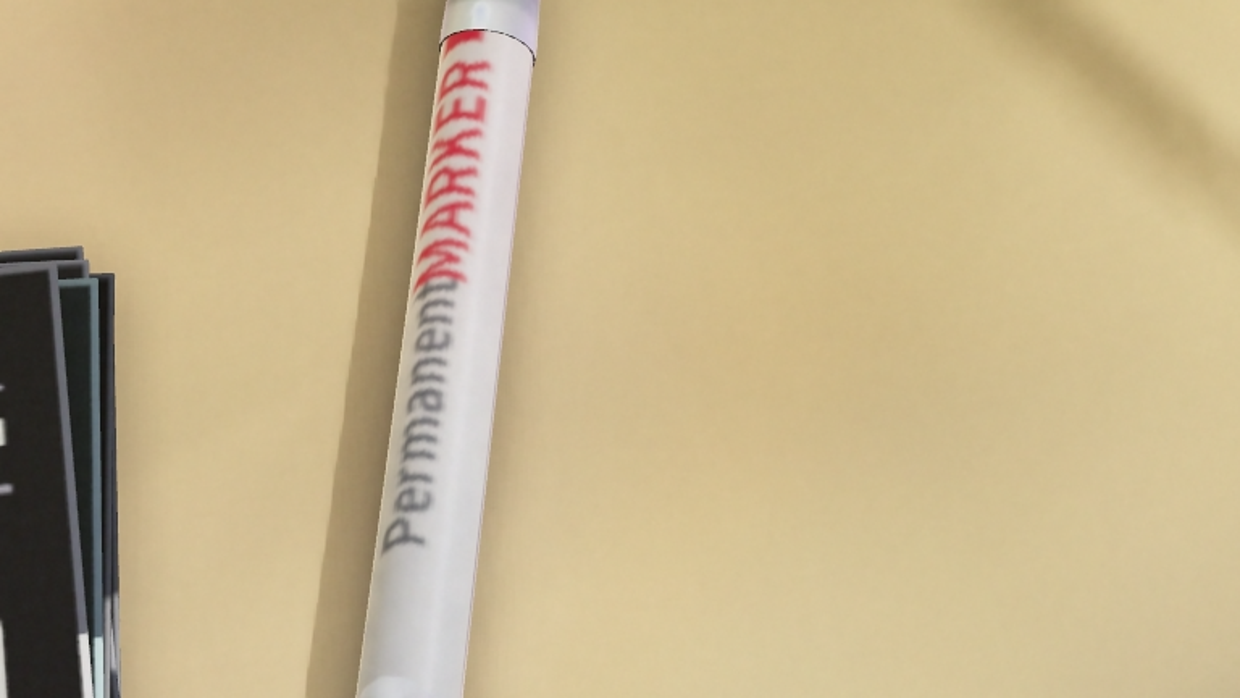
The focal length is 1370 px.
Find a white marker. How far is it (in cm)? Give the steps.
Position in the image: (483, 79)
Edges: (400, 361), (498, 374)
Size in the image = sqrt((498 - 400)^2 + (374 - 361)^2) = 99 px
Physical size ≈ 1.5 cm
Distance = focal length * physical size / size in the image = 1370 * 1.5 / 99 = 20.8 cm
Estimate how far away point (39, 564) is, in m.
0.162
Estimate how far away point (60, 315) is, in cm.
17.4
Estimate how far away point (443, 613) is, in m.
0.194
